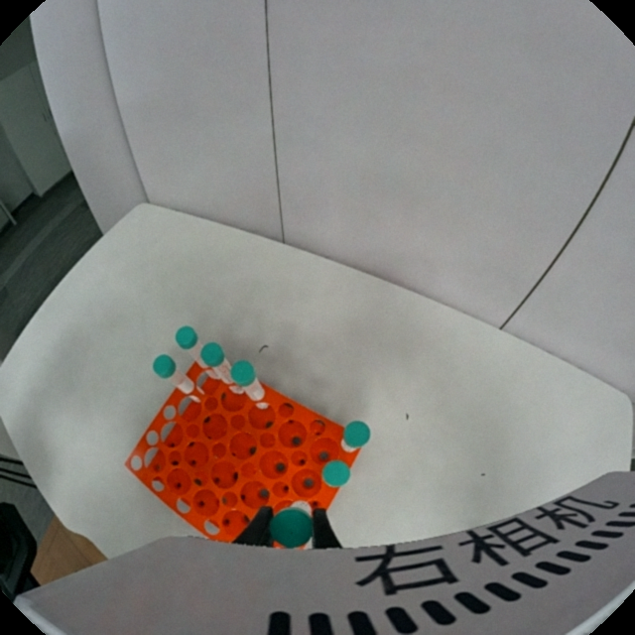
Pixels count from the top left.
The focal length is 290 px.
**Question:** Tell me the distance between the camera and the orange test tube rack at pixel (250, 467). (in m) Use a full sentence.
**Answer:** From the viewpoint of this photo, the orange test tube rack at pixel (250, 467) is 0.290 m away.

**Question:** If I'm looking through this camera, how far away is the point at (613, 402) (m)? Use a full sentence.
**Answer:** The estimated depth of the point at (613, 402) from the camera is 0.305 m.

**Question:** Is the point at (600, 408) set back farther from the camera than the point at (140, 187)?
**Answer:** No

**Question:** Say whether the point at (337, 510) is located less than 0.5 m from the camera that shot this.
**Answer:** Yes

